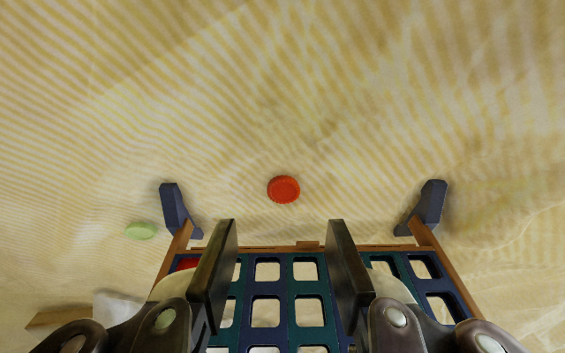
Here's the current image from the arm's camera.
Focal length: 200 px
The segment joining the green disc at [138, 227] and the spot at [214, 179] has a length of 11 centimeters.
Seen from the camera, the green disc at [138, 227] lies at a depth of 21 centimeters.
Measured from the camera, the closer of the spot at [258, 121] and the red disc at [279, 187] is the spot at [258, 121].
